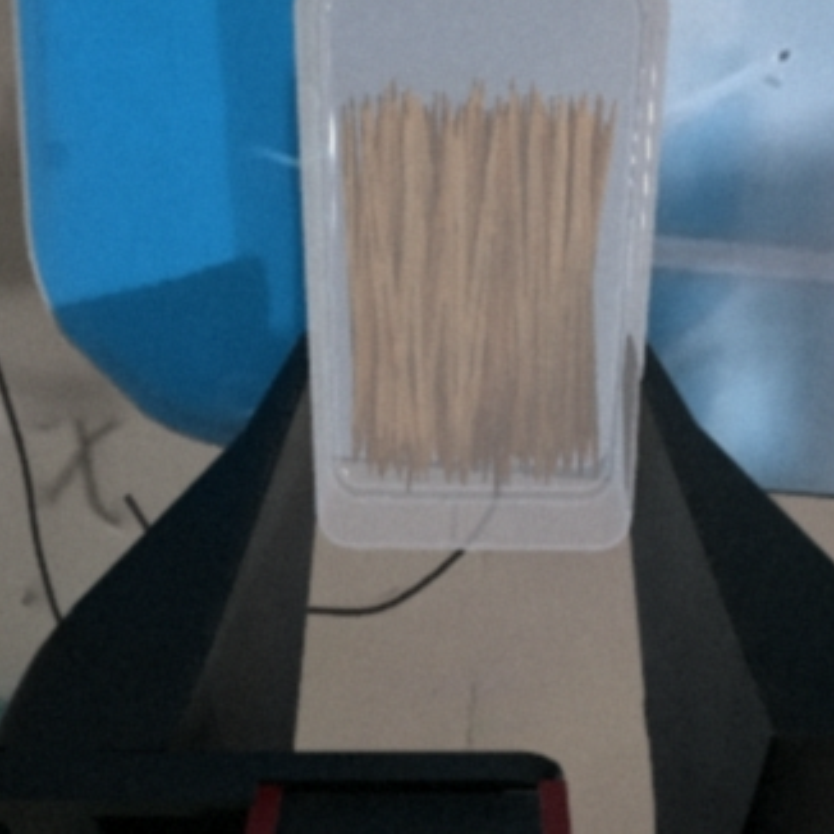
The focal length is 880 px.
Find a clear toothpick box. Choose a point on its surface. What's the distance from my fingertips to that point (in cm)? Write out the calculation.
Where the fingertips would meet: at (474, 393), depth ~ 16.4 cm
Clear toothpick box: at (431, 162), depth ~ 13.2 cm
Ahead = object depth - fingertip depth = 13.2 - 16.4 = -3.2 cm
Right of the fingertips ~ -0.7 cm
Down from the fingertips ~ -3.6 cm
Total distance = sqrt(ahead**2 + right**2 + down**2) = sqrt((-3.2)**2 + (-0.7)**2 + (-3.6)**2) = 4.9 cm
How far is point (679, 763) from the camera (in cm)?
12.7
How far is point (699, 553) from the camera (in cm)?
11.4
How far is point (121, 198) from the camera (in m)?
0.194
